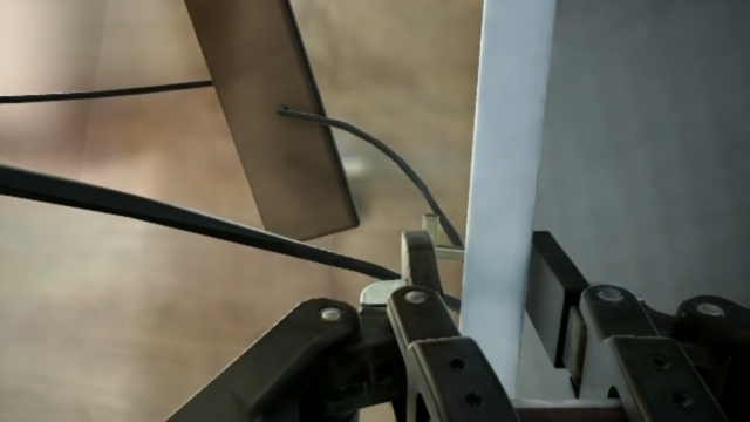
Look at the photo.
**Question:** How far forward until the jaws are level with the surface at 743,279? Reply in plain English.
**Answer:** 186 millimeters or so.

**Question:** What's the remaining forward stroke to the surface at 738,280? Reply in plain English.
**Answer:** 187 millimeters in the pointing direction.

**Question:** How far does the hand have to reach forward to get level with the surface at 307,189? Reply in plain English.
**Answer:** About 304 millimeters.

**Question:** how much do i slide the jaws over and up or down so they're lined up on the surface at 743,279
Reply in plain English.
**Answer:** Approximately 217 millimeters right and 108 millimeters down.

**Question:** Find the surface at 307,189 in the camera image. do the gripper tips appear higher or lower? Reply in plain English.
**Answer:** The gripper tips are lower in the camera image.

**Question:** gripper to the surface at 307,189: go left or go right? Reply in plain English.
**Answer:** Left, judging by the image.

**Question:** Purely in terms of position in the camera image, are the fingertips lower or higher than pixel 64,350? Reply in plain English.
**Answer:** The fingertips are higher in the camera image.

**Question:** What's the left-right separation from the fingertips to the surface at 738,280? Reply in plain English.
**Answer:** About 215 millimeters right, I think.

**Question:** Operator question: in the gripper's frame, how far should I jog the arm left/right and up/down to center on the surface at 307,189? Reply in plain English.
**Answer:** Go 82 millimeters left and 86 millimeters down.

